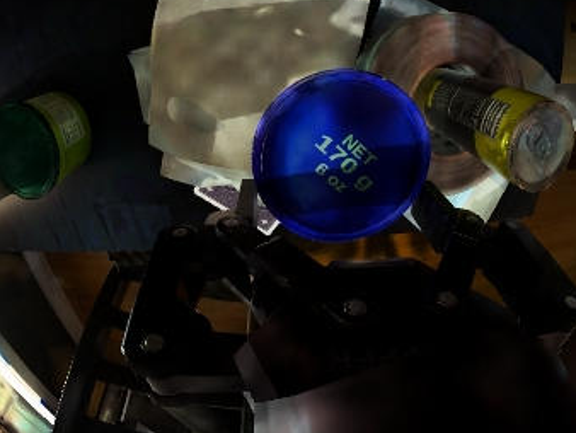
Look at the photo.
Query: Find the distance between the green lid at (28, 161) and the camera. Report lengths in inches.
Result: 8.4
Query: Compute the norm of the vector from the green lid at (28, 161) to the can at (544, 138). Report lengths in inches.
Result: 14.5
Query: Does the paper at (304, 31) appear deeper in the image than the blue round lid at (312, 137)? (yes/no)
Result: yes
Query: Where along the depth axis is the can at (544, 138), counting from the camera (inches)?
Result: 5.4
Query: What's the z-distance of the surface at (403, 96) from the camera (inches)?
Result: 5.2
Query: The surface at (304, 232) is less than 3 inches from camera, true? (yes/no)
Result: no
